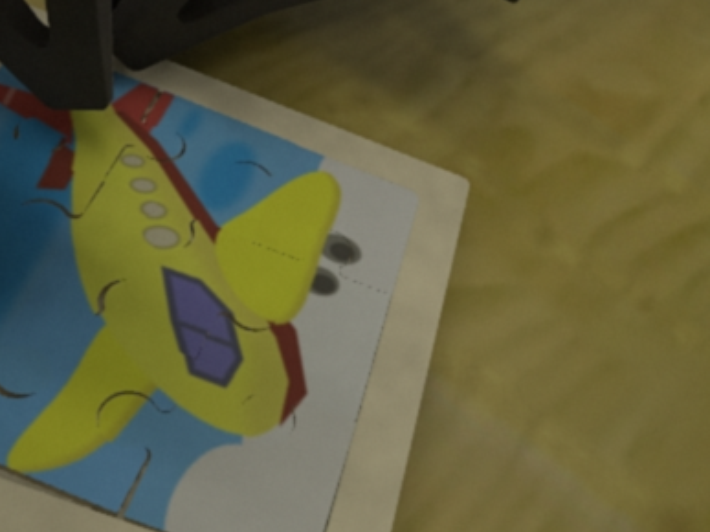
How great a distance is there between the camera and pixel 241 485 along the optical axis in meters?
0.144

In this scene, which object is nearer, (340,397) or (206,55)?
(340,397)

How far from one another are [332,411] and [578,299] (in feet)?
0.227

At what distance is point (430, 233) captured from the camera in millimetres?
190

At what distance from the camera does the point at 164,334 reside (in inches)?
6.19

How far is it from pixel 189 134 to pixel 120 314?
48 millimetres

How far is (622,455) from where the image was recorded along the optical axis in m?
0.175

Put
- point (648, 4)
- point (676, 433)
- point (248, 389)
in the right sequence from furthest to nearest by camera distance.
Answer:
point (648, 4) > point (676, 433) > point (248, 389)

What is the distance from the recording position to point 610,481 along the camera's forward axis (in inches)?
6.71

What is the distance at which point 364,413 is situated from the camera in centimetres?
15.9

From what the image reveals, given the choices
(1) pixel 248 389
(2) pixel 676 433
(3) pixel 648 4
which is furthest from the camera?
(3) pixel 648 4

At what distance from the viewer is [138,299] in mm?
160

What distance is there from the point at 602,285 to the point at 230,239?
0.086 metres

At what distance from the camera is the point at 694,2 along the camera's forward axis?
296 mm

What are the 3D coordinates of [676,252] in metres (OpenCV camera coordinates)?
(0.079, -0.003, 0.216)

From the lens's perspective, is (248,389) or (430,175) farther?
(430,175)

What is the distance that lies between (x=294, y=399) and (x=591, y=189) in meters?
0.104

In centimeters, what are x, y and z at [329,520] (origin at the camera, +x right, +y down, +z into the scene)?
(-0.4, 4.1, 14.5)

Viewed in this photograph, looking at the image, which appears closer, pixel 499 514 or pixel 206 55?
pixel 499 514

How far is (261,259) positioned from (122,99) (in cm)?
4.8

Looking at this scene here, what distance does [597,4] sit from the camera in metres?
0.277

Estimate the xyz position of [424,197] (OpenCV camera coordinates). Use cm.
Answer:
(1.5, -1.5, 19.7)
